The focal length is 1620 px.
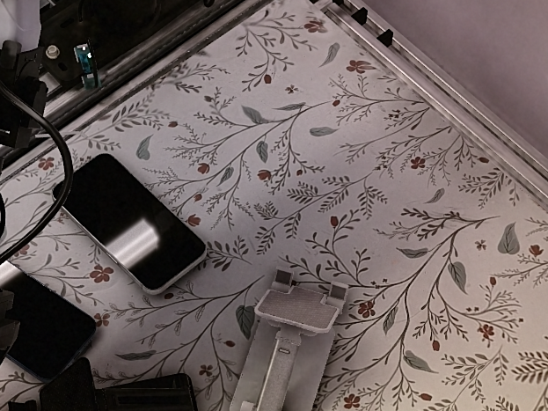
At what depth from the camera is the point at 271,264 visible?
1453mm

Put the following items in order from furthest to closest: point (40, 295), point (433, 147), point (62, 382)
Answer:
point (433, 147) > point (40, 295) > point (62, 382)

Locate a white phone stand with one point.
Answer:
[269, 369]

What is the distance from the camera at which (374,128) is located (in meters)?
1.533

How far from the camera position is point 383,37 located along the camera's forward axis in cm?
162.2

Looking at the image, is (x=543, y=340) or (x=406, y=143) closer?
(x=543, y=340)

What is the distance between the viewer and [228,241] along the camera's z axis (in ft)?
4.804

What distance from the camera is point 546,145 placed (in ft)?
5.169

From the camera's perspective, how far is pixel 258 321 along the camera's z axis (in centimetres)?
142.3

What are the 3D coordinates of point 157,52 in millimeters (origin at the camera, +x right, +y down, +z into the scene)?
(-114, -151, 1597)

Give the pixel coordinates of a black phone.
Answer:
(119, 216)

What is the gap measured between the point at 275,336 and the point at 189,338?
0.075 meters

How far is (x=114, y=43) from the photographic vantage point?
1.560m

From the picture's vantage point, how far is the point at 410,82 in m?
1.594

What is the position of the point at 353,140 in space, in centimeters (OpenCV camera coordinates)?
(7.4, -6.1, 152.6)

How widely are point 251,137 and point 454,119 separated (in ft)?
0.665

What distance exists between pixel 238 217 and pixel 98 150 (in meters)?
0.150

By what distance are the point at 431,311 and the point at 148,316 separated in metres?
0.249

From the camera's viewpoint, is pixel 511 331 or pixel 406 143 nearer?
pixel 511 331
